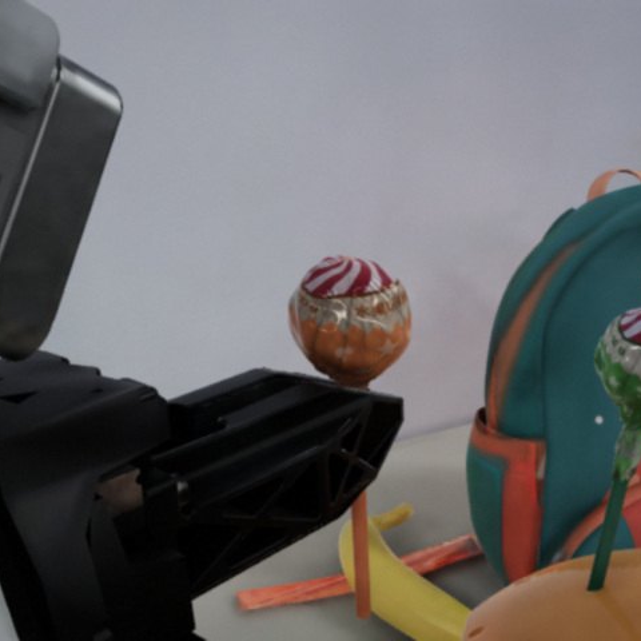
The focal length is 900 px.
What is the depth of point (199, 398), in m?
0.18
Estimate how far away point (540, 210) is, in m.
0.87
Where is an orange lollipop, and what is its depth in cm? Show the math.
Pixel: (371, 322)
Edge pixels: (306, 273), (395, 362)
Size in pixels = √((395 − 306)² + (362 − 273)²) = 126 px
True size ≈ 2.7 cm
Distance from the camera = focal length × true size ÷ size in pixels = 900 × 2.7 ÷ 126 = 19.3 cm
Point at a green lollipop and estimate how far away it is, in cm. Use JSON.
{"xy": [638, 357], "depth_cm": 21.4}
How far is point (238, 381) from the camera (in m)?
0.19
